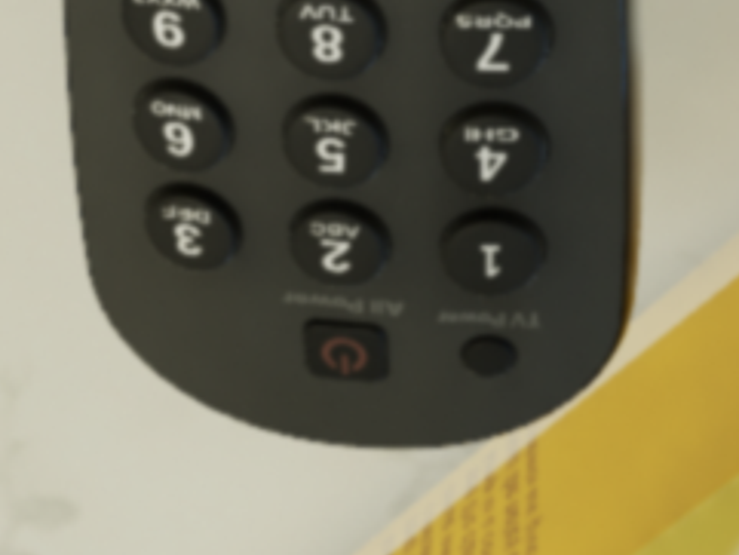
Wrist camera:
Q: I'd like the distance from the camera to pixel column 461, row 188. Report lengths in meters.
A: 0.174
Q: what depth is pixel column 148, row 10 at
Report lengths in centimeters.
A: 17.0
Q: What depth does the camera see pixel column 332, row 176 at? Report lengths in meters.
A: 0.175
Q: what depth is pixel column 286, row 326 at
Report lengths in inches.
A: 7.4
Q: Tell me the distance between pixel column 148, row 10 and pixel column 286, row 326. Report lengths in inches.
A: 1.3
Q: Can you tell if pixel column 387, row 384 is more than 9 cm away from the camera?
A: Yes
